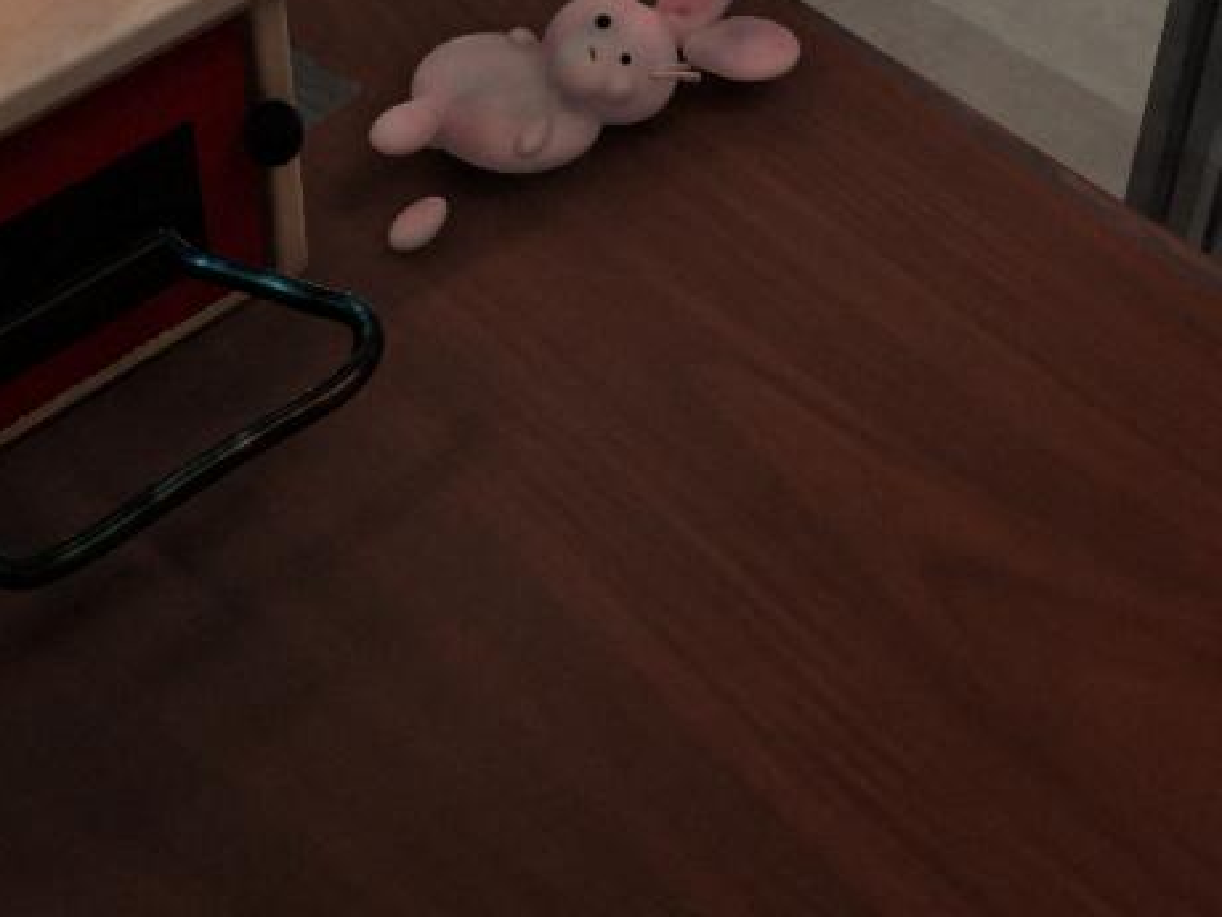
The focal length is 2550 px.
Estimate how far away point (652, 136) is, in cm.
64.7
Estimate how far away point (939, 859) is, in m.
0.499
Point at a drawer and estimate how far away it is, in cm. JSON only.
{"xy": [174, 187], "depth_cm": 56.2}
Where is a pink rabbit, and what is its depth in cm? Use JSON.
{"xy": [495, 120], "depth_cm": 62.0}
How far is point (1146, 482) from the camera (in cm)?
56.7
